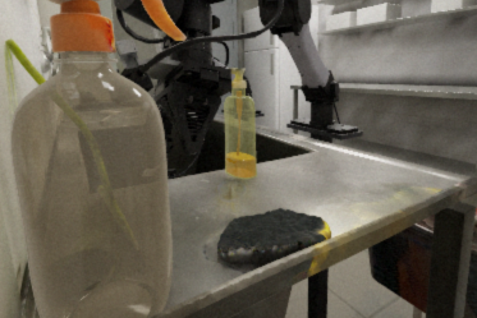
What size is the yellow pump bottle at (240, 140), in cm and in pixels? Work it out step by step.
Physical size ≈ 14.4 cm
Edges: (239, 88), (241, 178)
Size in the image = sqrt((241 - 239)^2 + (178 - 88)^2) = 90 px
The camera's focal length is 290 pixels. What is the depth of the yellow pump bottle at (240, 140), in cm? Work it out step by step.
Distance from the camera = focal length * physical size / size in the image = 290 * 14.4 / 90 = 46.4 cm
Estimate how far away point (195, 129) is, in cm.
36.5
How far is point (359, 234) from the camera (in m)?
0.253
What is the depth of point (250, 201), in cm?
38.6
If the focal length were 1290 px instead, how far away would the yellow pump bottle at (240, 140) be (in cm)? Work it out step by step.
Distance from the camera = focal length * physical size / size in the image = 1290 * 14.4 / 90 = 206.4 cm
